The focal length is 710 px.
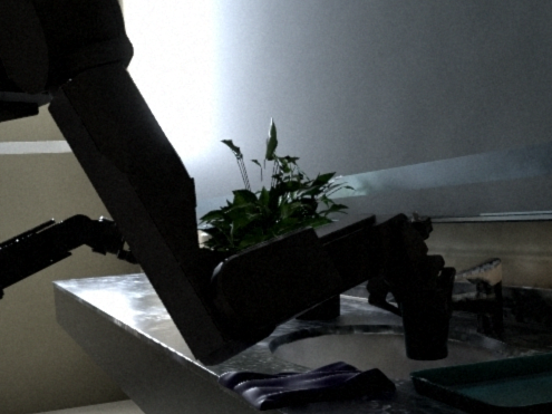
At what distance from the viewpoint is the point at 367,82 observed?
5.434 ft

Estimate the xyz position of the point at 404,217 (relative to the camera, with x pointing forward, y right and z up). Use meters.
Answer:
(0.983, 0.173, -0.015)

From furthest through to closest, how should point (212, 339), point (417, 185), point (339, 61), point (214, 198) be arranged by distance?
1. point (214, 198)
2. point (339, 61)
3. point (417, 185)
4. point (212, 339)

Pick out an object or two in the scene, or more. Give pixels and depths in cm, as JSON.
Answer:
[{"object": "purple cloth", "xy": [347, 379], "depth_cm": 85.9}, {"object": "plant", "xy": [259, 214], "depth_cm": 161.4}]

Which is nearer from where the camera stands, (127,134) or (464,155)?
(127,134)

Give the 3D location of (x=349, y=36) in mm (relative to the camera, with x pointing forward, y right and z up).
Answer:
(1721, 167, 390)

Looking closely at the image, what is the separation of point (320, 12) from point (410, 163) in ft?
1.776

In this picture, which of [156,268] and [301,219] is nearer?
[156,268]

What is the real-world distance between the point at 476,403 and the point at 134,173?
1.383 ft

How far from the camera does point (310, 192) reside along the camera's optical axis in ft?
5.778

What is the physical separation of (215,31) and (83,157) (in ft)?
6.185

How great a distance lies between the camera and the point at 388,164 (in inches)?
62.52

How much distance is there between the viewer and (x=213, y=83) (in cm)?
261.9

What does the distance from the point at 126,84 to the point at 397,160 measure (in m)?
0.884

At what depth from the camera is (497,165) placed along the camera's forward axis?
4.180 feet

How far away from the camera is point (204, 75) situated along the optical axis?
8.879ft

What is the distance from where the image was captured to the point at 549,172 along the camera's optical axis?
45.98 inches

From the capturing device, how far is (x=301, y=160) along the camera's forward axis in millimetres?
1983
